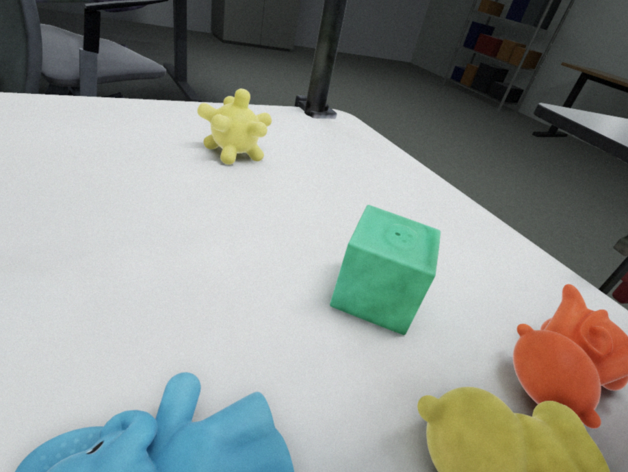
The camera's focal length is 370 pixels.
What's the distance from my viewpoint to the orange toy near 568,370?
A: 19.1 centimetres B: 33.9 centimetres C: 60.0 centimetres
A
What's the distance from my viewpoint to the spot at 170,262?
A: 25.2 centimetres B: 52.0 centimetres C: 12.3 centimetres
A
What's the distance from my viewpoint to the green block near 384,290?
A: 22.3 centimetres B: 38.8 centimetres
A
What's the distance from my viewpoint to the yellow knobby toy near 241,133?
A: 36.9 centimetres B: 74.1 centimetres C: 299.0 centimetres D: 148.8 centimetres
A
What's the distance from my viewpoint to the spot at 118,105?
A: 44.3 centimetres B: 24.9 centimetres
A
What's the distance from my viewpoint to the spot at 109,325?
A: 20.5 centimetres B: 11.4 centimetres
A
Quick one: depth of the spot at 53,424?
A: 7.4 centimetres B: 16.1 centimetres
B
Depth-wise, how much farther is the spot at 555,118 than the spot at 153,221?
A: 14.0 centimetres B: 8.4 centimetres
A
